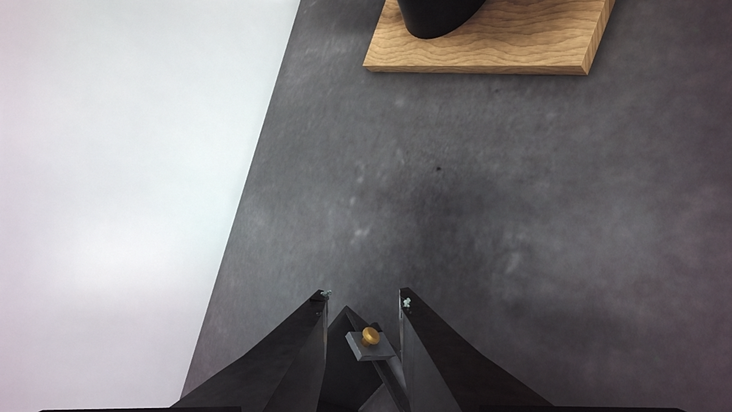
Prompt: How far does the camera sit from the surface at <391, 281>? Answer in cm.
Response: 29.7

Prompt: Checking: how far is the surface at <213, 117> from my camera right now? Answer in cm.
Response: 48.8

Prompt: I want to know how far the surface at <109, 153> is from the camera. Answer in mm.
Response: 423

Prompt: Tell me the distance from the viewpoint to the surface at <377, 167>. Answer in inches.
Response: 13.2

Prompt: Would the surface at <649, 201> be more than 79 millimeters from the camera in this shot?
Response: yes

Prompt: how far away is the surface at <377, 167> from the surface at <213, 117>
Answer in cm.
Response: 25.9

